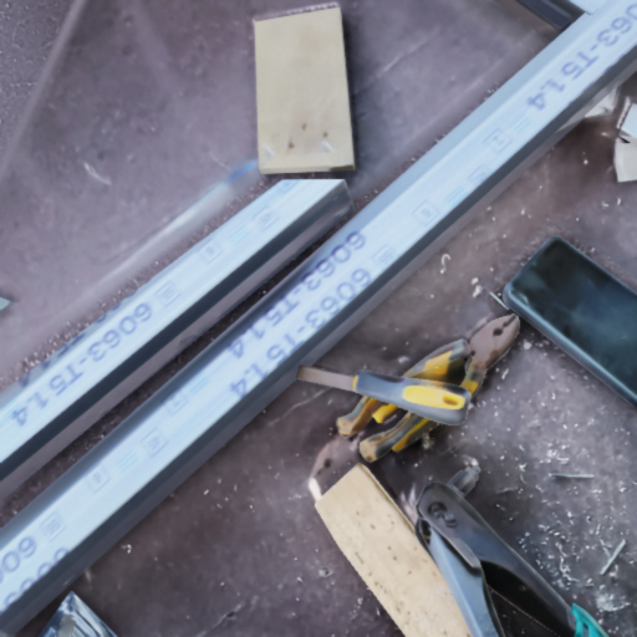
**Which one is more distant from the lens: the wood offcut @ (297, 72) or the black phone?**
the wood offcut

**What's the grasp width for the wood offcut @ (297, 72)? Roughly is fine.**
0.11 m

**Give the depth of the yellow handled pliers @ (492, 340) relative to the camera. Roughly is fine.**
0.66 m

